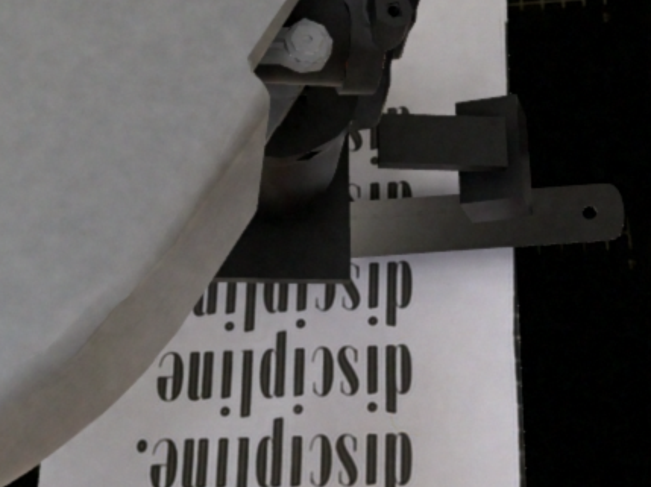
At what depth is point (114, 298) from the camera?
0.900 feet

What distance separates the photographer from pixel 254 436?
1.775 feet

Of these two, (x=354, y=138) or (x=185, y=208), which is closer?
(x=185, y=208)

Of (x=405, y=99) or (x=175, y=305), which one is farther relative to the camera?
(x=405, y=99)

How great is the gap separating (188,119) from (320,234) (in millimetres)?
173

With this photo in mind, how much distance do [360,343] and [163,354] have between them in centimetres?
9.0

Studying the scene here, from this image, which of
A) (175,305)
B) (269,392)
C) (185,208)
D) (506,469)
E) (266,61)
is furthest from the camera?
(269,392)

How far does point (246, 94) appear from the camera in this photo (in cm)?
29.0

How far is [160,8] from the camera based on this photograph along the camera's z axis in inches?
11.53

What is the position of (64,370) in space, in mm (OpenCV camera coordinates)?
(-57, 28, 278)

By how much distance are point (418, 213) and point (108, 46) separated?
27.5 cm

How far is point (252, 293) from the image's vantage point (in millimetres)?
563

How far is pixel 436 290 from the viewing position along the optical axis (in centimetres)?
54.5

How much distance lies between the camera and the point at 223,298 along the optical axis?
565 mm

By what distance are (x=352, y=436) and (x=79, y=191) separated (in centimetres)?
27.9

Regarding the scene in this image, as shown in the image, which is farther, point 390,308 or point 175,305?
point 390,308

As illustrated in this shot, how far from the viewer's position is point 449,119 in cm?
45.7

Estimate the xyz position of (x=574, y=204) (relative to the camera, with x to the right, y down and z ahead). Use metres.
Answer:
(0.109, -0.017, 0.535)

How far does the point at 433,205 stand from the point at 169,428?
0.152 meters

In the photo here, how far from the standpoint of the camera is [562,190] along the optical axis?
53.7 cm

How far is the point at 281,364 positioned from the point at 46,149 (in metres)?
0.283

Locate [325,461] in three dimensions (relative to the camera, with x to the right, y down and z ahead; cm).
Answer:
(0.0, 9.3, 53.1)

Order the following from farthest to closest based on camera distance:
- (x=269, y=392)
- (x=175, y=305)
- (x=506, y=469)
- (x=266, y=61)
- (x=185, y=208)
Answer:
1. (x=269, y=392)
2. (x=506, y=469)
3. (x=175, y=305)
4. (x=266, y=61)
5. (x=185, y=208)
